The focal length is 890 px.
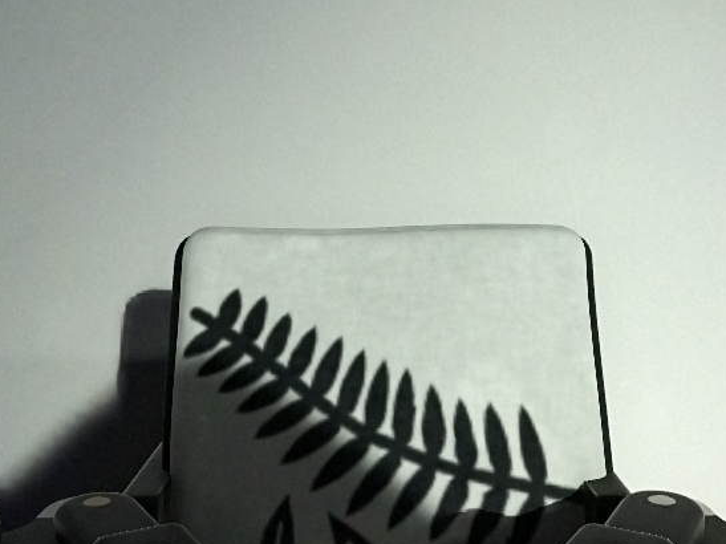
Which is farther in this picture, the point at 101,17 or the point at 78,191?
the point at 101,17

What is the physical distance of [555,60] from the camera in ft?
0.899

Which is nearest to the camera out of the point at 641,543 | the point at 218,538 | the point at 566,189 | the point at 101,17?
the point at 641,543

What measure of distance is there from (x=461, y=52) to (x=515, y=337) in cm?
14.5

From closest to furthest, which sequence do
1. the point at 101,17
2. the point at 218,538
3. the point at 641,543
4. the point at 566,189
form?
the point at 641,543 → the point at 218,538 → the point at 566,189 → the point at 101,17

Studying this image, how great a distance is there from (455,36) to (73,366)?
0.150m

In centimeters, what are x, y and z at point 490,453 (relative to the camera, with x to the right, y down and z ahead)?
(2.1, 3.0, 14.6)

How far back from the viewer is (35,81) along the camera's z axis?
272mm

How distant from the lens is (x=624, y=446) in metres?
0.230

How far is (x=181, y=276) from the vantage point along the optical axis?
16.2 centimetres

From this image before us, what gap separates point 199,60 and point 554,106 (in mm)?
109

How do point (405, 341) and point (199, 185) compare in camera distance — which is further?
point (199, 185)

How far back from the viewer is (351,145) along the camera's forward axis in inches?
10.37

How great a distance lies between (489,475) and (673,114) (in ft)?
0.535

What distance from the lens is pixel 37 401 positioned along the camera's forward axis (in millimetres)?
235

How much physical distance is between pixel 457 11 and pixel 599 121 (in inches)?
2.25

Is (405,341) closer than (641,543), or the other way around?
(641,543)

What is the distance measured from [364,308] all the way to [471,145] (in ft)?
0.392

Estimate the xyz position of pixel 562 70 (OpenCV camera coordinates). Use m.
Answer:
(0.061, -0.061, 0.273)

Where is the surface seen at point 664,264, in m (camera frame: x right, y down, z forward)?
(0.084, -0.002, 0.249)

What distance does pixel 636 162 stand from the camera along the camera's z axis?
0.856 ft

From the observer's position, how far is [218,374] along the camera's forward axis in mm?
153

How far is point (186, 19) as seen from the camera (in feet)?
0.919
